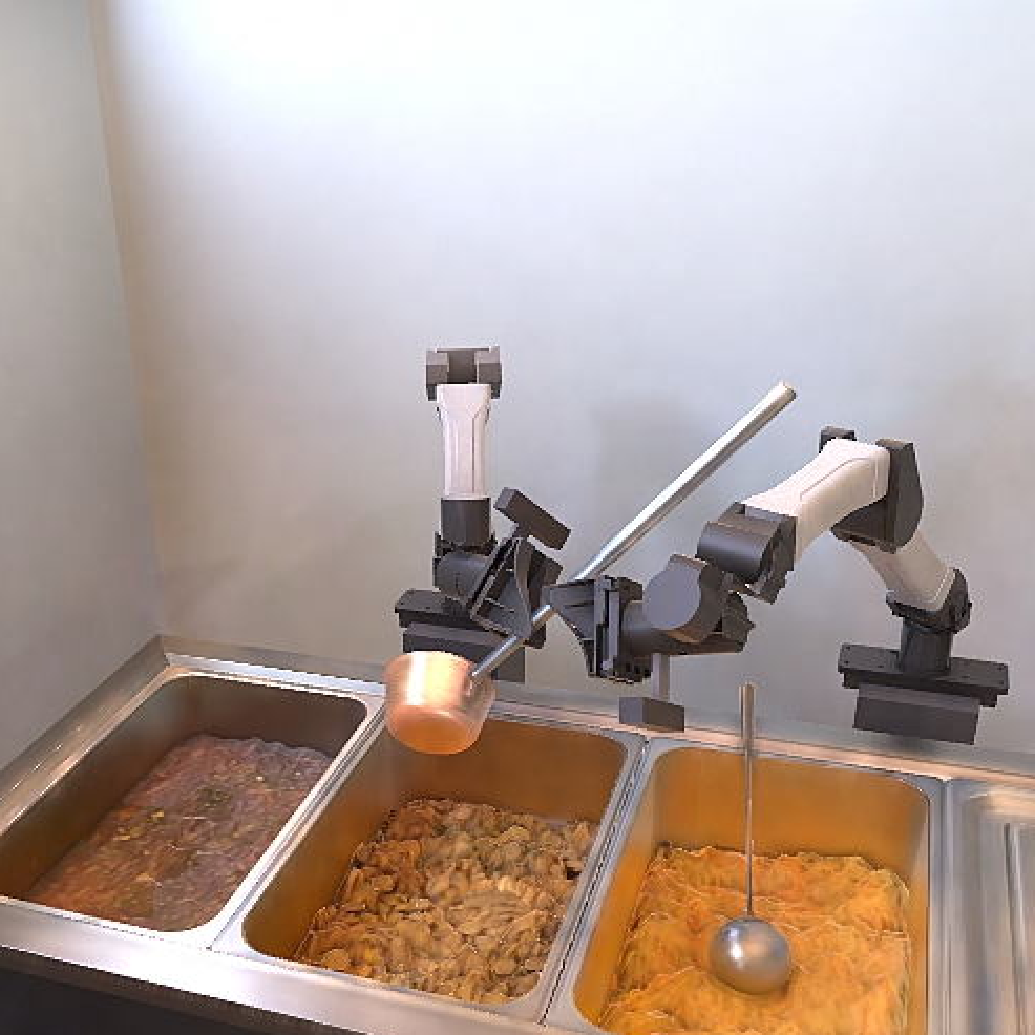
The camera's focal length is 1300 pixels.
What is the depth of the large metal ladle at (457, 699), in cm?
143.8
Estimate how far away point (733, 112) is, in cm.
169.7
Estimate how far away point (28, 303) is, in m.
1.928
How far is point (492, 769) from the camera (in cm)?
166.9
